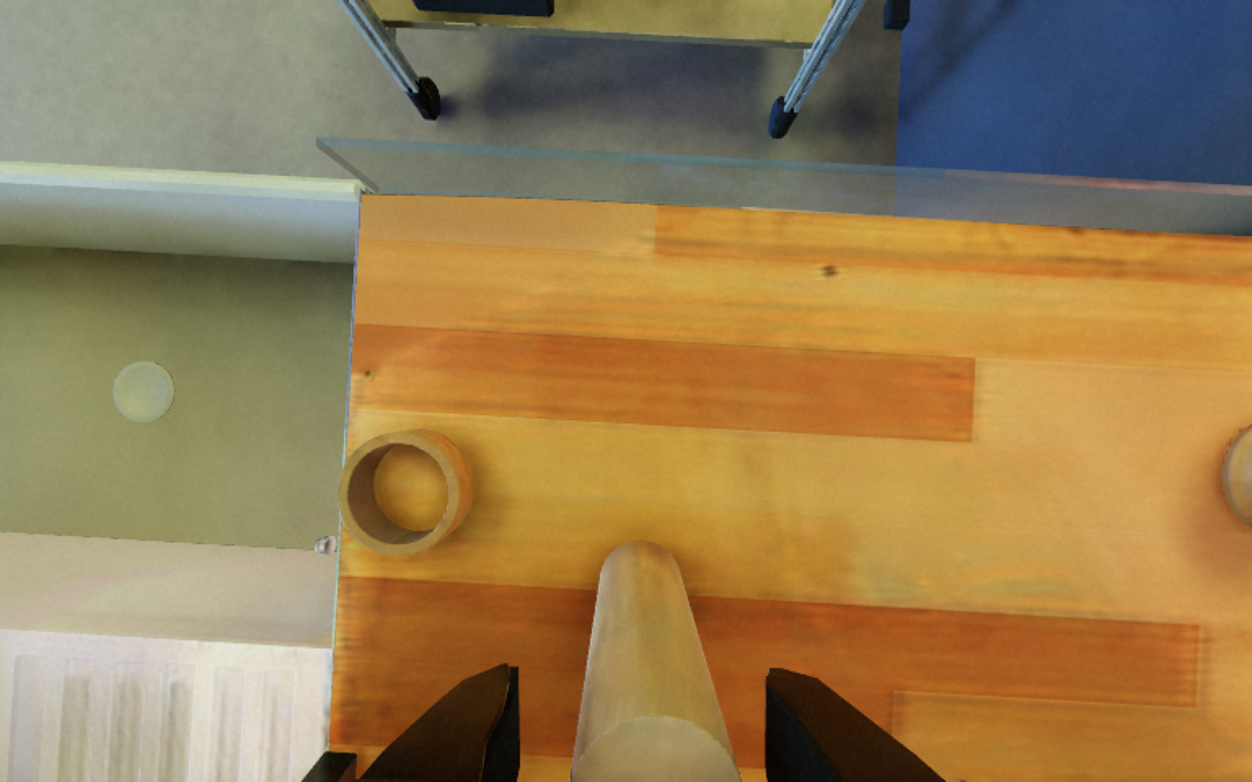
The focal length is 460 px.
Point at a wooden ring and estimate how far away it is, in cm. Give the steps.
Pixel: (457, 468)
Edge pixels: (405, 430), (405, 555)
Size in pixels = 555 - 430 = 125 px
True size ≈ 4.0 cm
Depth = focal length · true size / size in pixels = 460 · 4.0 / 125 = 14.7 cm
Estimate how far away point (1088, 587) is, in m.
0.164
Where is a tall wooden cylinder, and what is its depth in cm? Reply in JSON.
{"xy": [654, 691], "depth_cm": 8.0}
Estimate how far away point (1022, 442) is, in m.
0.165
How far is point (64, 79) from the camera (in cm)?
71.1
